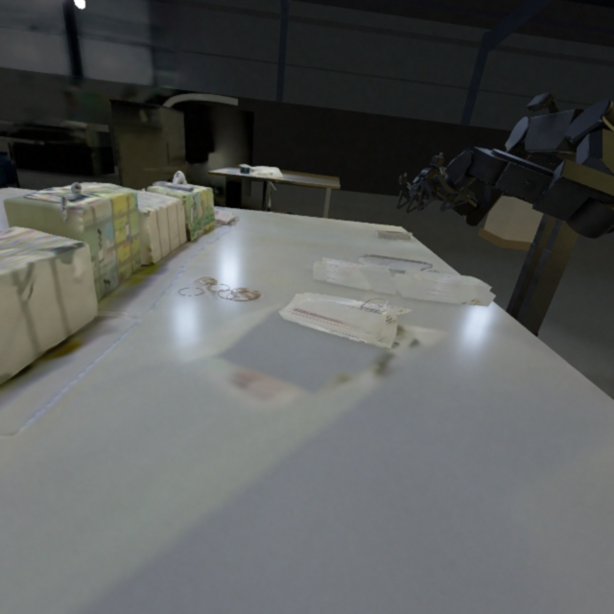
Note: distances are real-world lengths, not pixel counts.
The spot at pixel (552, 260) and the spot at pixel (5, 343) sit about 1.564 meters from each other.
The nearer to the camera, of the spot at pixel (321, 309) and the spot at pixel (0, 299), is the spot at pixel (0, 299).
The distance from the camera to the spot at pixel (61, 329) comes out to 0.607 meters.
Measured from the camera, the spot at pixel (534, 306) is 1.363 meters away.
The difference in camera distance, the spot at pixel (552, 260) minus the spot at pixel (429, 288), is 0.335 meters.
The estimated depth of the spot at pixel (5, 343) from the camera is 0.497 meters.
As the crow flies, the spot at pixel (321, 309) to the spot at pixel (61, 329) is 0.475 meters.
